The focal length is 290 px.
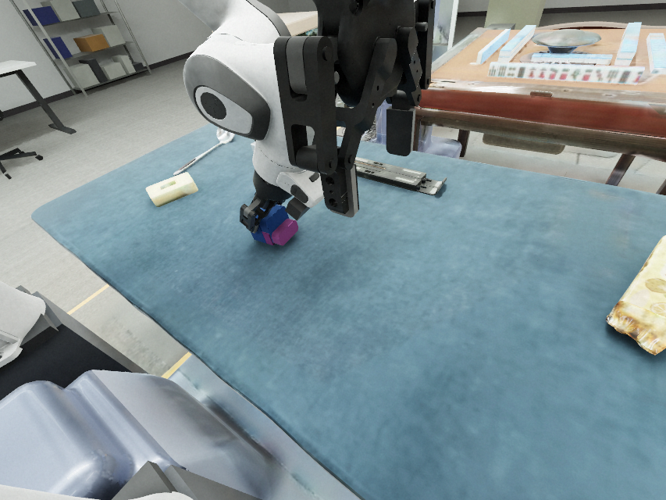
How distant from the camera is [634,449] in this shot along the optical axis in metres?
0.307

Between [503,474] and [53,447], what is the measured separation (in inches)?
20.23

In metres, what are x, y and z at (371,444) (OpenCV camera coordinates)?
(0.045, 0.226, 0.341)

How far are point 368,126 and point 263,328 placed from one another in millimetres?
385

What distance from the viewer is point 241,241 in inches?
24.75

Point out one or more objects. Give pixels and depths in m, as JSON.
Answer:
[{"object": "folding laptop stand", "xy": [399, 180], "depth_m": 0.690}]

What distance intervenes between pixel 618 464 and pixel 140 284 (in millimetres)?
739

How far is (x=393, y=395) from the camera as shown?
375mm

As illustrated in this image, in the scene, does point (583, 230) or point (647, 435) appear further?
point (583, 230)

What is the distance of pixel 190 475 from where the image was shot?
1.235ft

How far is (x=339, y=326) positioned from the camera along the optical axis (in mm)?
456

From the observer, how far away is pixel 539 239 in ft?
1.743

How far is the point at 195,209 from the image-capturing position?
73.8 centimetres

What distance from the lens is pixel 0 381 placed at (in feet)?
1.607

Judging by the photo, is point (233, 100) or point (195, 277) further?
point (195, 277)

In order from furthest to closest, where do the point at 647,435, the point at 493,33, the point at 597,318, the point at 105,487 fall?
1. the point at 493,33
2. the point at 597,318
3. the point at 105,487
4. the point at 647,435

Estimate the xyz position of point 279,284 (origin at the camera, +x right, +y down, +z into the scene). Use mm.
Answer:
(-95, 63, 531)

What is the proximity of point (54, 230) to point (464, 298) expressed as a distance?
0.958 m
